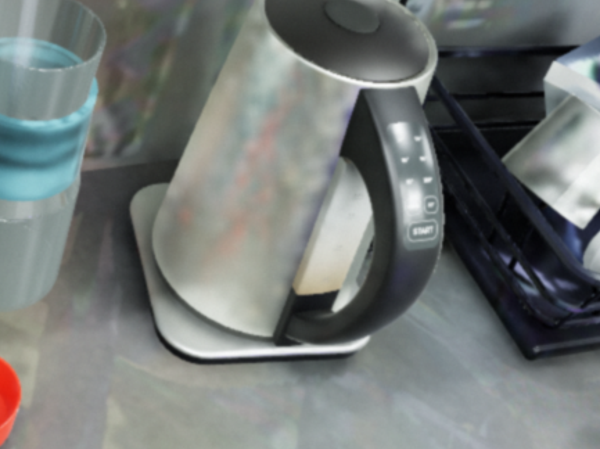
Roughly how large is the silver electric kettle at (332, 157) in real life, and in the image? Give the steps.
Real size: about 24.9 cm
Endpoints: (251, 340), (401, 4)
Size in the image = sqrt((401 - 251)^2 + (340 - 4)^2) = 368 px
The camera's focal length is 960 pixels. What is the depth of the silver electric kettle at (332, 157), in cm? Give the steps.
Distance from the camera = focal length * real size / size in the image = 960 * 24.9 / 368 = 65.0 cm
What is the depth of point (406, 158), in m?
0.54
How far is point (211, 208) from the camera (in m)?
0.63
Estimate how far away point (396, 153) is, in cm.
53.6
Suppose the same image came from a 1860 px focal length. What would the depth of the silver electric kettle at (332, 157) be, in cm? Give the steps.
Distance from the camera = focal length * real size / size in the image = 1860 * 24.9 / 368 = 125.9 cm
